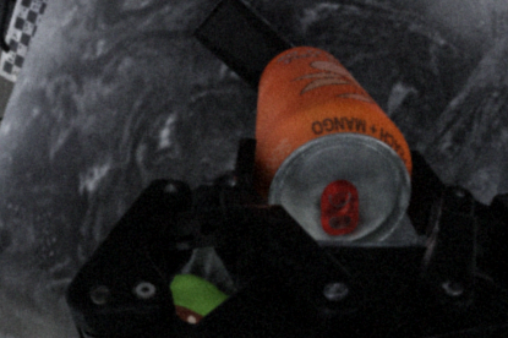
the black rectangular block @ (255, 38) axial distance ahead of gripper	14 cm.
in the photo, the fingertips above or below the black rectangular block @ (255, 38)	Below.
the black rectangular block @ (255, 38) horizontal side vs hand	Left.
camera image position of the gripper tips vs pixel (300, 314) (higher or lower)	Higher.
